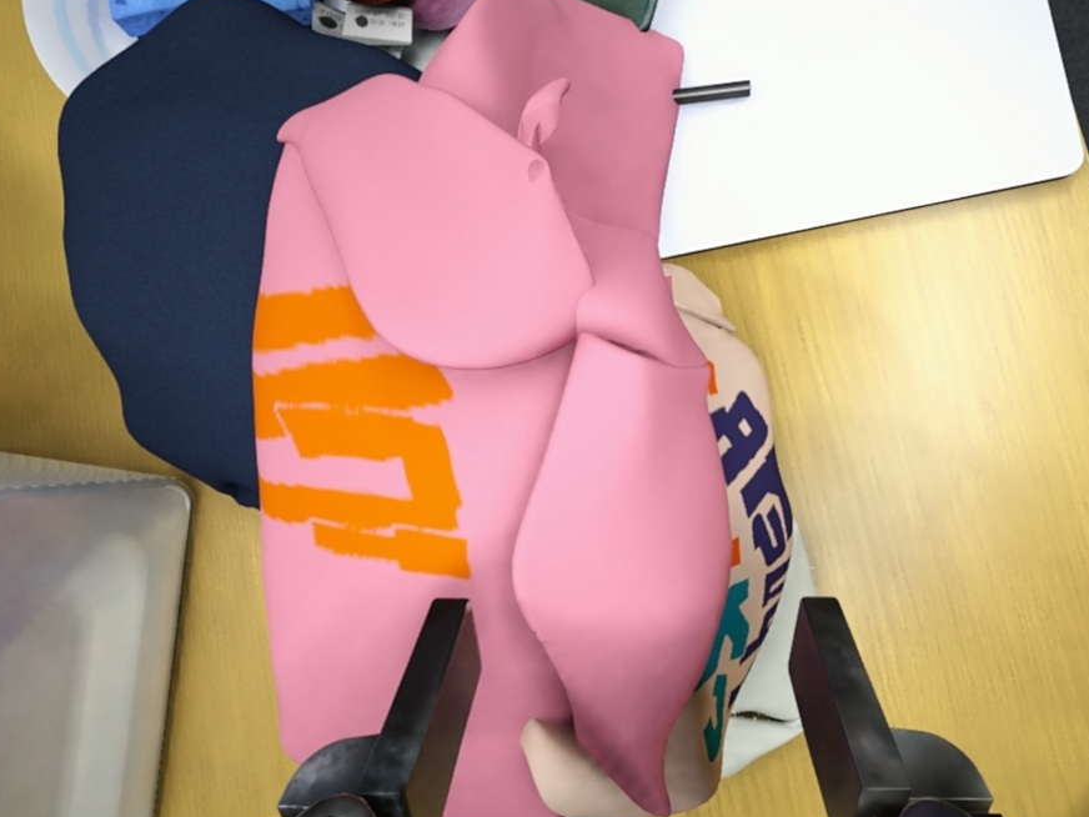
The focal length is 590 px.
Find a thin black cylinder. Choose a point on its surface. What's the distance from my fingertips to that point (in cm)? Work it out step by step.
Where the fingertips would meet: at (632, 608), depth: about 12.5 cm
Thin black cylinder: at (712, 91), depth: about 27.4 cm
Forward = object depth - fingertip depth = 27.4 - 12.5 = 14.9 cm
Right of the fingertips: about 3.8 cm
Down from the fingertips: about -19.0 cm
Straight-line distance = sqrt(forward^2 + right^2 + down^2) = sqrt(14.9^2 + 3.8^2 + (-19.0)^2) = 24.4 cm
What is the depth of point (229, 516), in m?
0.307
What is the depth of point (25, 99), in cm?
34.4
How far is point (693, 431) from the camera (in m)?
0.142
